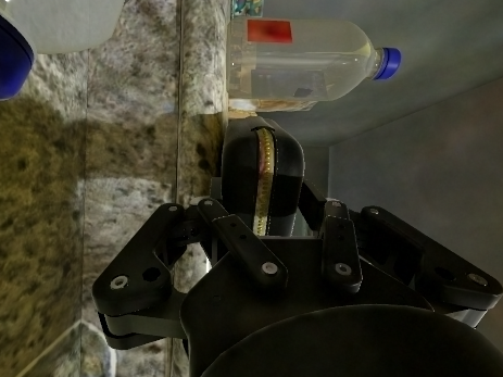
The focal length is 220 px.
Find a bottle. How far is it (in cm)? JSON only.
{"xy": [342, 60], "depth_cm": 20.3}
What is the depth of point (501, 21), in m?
1.009
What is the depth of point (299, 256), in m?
0.087
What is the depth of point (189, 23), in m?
0.177
